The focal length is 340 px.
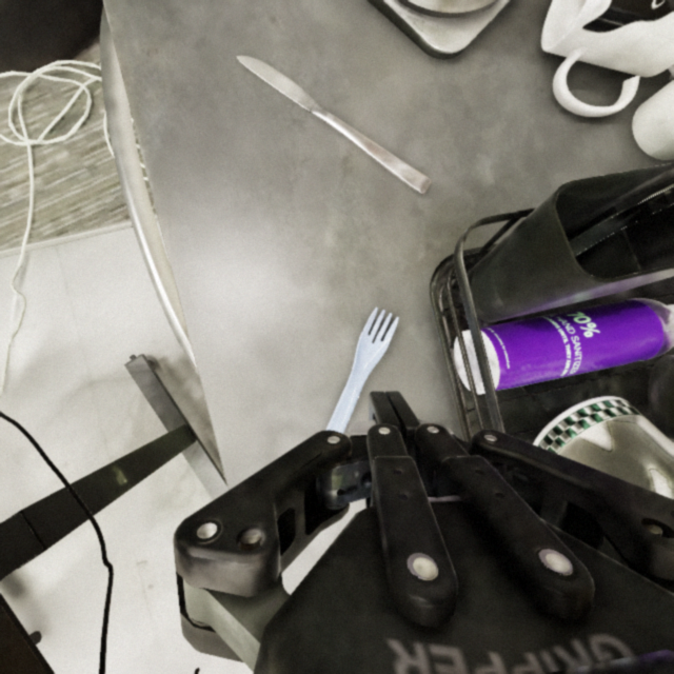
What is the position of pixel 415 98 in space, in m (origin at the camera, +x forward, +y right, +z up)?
(0.331, 0.077, 0.234)

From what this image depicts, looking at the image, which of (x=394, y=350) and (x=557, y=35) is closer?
(x=394, y=350)

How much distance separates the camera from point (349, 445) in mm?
109

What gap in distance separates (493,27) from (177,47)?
312 millimetres

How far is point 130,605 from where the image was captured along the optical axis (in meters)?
1.087

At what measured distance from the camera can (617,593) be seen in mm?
64

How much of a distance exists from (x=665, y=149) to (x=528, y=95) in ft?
0.465

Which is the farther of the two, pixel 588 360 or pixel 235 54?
pixel 235 54

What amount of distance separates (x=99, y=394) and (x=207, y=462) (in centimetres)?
44.0

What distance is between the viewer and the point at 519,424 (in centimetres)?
30.3

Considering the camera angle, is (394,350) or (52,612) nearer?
(394,350)

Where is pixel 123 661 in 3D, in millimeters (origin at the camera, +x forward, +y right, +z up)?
(1076, -680, -1035)

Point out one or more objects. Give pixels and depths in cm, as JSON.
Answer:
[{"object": "black dish rack", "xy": [474, 319], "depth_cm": 19.3}, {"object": "blue fork", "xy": [360, 364], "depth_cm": 31.0}, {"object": "purple bottle", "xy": [621, 330], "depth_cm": 23.2}, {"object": "silver knife", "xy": [418, 179], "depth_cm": 32.2}]

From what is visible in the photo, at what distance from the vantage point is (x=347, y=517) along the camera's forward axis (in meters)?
0.304

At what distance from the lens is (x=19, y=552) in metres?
0.435

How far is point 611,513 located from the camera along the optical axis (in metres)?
0.084

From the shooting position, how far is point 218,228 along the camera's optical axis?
1.022 ft

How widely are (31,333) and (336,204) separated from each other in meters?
1.293
